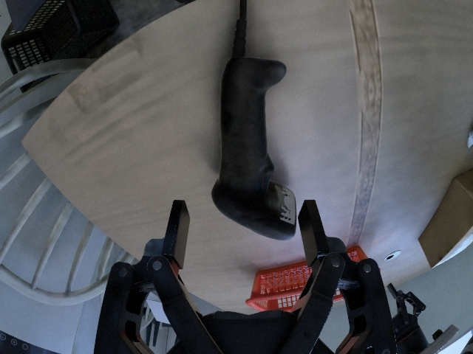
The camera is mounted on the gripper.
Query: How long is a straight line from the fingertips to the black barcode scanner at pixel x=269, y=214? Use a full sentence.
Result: The distance from the fingertips to the black barcode scanner at pixel x=269, y=214 is 5.6 cm.
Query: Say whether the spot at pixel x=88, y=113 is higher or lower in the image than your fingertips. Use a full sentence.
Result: The spot at pixel x=88, y=113 is higher in the image.
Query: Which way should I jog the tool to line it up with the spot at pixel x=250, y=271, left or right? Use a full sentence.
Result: The spot at pixel x=250, y=271 is positioned to the gripper's right.
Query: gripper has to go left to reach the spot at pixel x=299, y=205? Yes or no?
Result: no
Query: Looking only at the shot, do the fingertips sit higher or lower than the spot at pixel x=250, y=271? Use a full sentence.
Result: The fingertips are higher in the shot.
